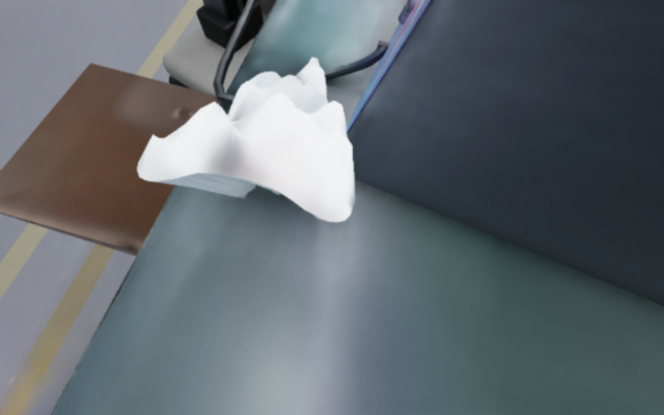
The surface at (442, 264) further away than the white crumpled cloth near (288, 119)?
Yes.
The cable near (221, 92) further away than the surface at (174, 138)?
Yes.
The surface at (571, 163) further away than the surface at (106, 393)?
No.
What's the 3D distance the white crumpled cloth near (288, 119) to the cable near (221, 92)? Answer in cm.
8.0 centimetres.
